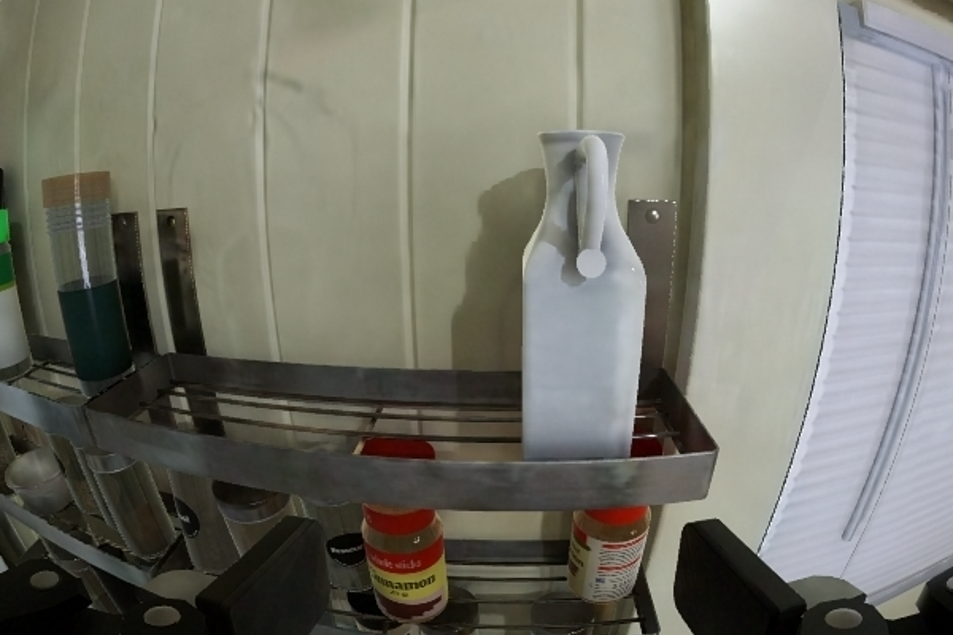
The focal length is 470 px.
the lidded jar at 102,356 L/R of the jaws	Left
lateral and vertical gripper move to the red lidded jar at 402,589	Left: 6 cm and down: 10 cm
the point at 723,456 lateral offset from jaws	Right: 13 cm
the lidded jar at 102,356 approach depth from the fingertips	12 cm
claw alignment to the point at 266,267	Left: 14 cm and up: 7 cm
